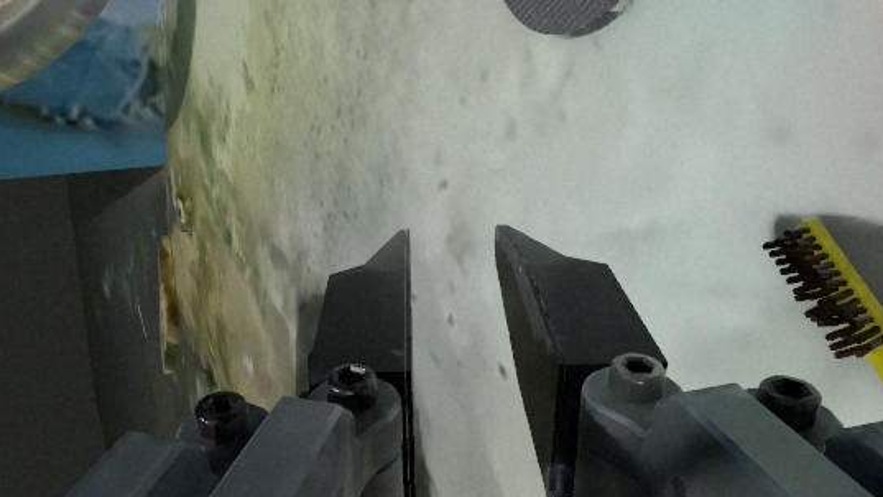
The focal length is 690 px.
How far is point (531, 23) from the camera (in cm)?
30.6
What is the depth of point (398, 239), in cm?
12.3
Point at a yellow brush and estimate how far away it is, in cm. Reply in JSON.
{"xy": [837, 272], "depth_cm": 20.7}
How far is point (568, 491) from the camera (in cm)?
8.6
